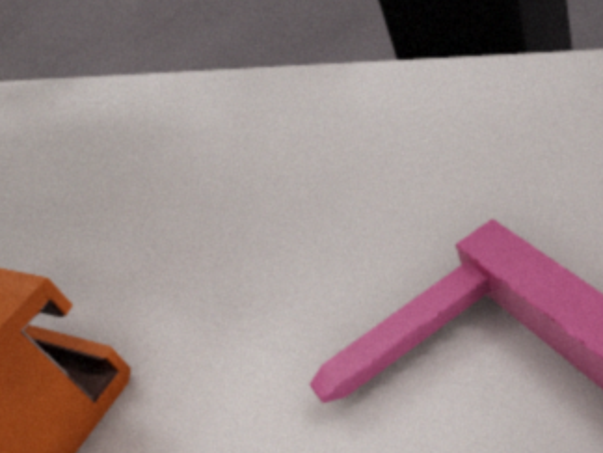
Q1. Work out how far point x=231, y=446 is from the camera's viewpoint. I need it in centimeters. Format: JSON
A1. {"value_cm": 12.9}

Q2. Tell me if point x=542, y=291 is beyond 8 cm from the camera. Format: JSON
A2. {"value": true}

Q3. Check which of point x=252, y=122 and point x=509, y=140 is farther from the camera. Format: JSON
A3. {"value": "point x=252, y=122"}

